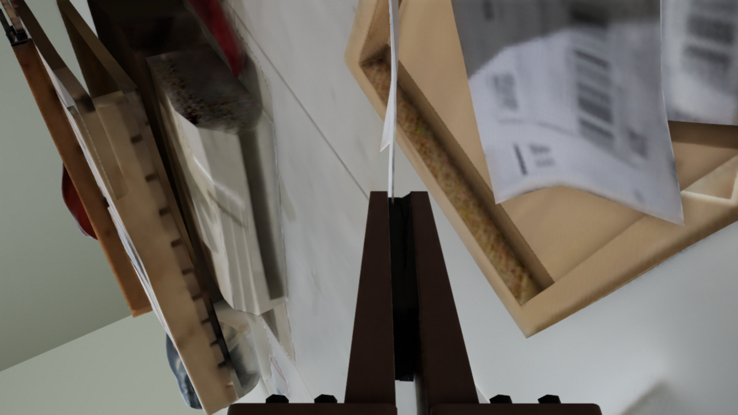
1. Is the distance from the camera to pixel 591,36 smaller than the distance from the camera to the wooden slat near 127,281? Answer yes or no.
yes
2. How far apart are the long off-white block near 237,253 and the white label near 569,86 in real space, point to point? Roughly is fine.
56cm
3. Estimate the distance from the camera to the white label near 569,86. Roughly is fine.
18cm
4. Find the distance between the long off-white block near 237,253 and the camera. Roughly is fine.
69cm
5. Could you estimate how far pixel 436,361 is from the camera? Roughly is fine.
11cm
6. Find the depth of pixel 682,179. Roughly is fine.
19cm
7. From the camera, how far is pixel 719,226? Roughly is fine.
17cm
